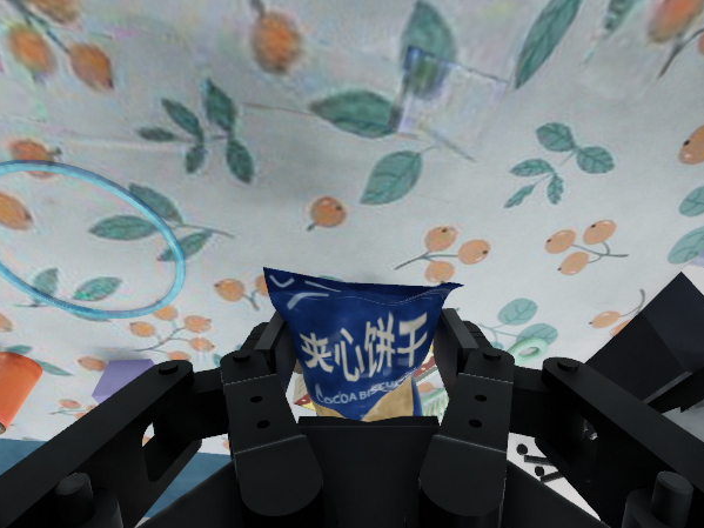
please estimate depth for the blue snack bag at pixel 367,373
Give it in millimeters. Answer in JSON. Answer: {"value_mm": 148}
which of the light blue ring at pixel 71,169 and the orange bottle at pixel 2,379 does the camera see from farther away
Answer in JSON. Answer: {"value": "orange bottle"}
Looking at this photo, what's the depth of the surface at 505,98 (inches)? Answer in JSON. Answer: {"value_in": 7.9}
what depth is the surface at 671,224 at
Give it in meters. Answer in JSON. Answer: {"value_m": 0.258}
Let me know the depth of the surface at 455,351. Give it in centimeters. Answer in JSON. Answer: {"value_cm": 12.2}
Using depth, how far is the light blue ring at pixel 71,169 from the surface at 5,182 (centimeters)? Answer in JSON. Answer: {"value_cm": 4.7}
